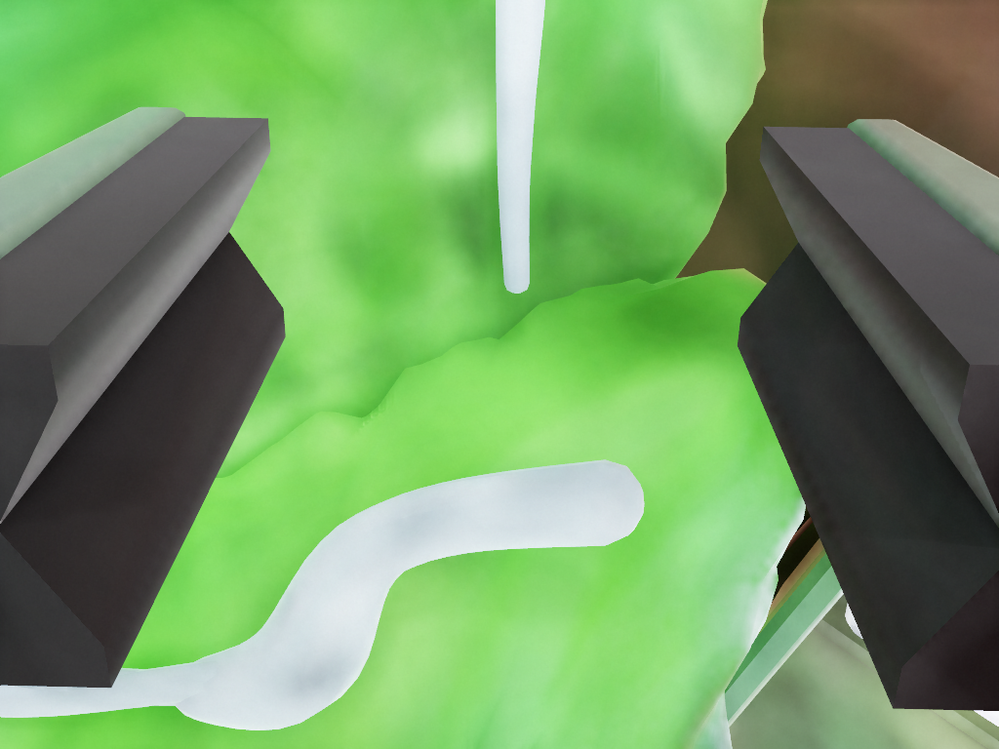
(1) State the distance between the gripper fingertips and the point at (789,724).
Solution: About 29.5 centimeters.
(2) How far must the end effector move forward until its tips are level with the point at (760,478)?
Solution: 9.1 centimeters more.
(3) the move, not forward, that aims the claw at the point at (760,478)?
Solution: About 5.0 centimeters to the right and 8.2 centimeters down.
(4) How far forward, along the gripper's axis, is the point at (288,418) from the tips of the jaws?
Solution: Something like 7.7 centimeters.
(5) Which way to the point at (288,418) from the tool tip, left or right?
Solution: For the point at (288,418), it's left.
(6) How far above or below the gripper's pointing line is the point at (288,418) in the wrist camera image?
Solution: 6.2 centimeters down.
